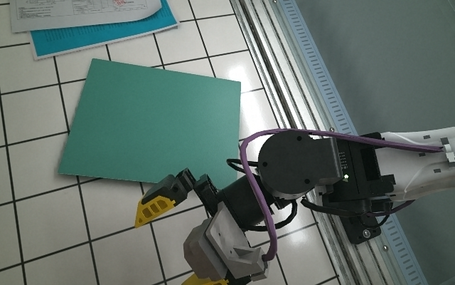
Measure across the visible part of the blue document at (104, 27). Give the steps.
Actual span ≈ 29.7 cm
Opposite edges: (30, 45), (174, 12)
Apparent span = sqrt((174 - 30)^2 + (45 - 12)^2) = 148 px
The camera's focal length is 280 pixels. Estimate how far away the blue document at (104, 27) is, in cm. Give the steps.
Depth = focal length * actual span / apparent span = 280 * 29.7 / 148 = 56.2 cm
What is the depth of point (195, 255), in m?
0.23
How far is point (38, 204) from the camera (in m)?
0.46
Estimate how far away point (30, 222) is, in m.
0.45
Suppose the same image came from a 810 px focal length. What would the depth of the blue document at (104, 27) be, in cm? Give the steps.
Depth = focal length * actual span / apparent span = 810 * 29.7 / 148 = 162.5 cm
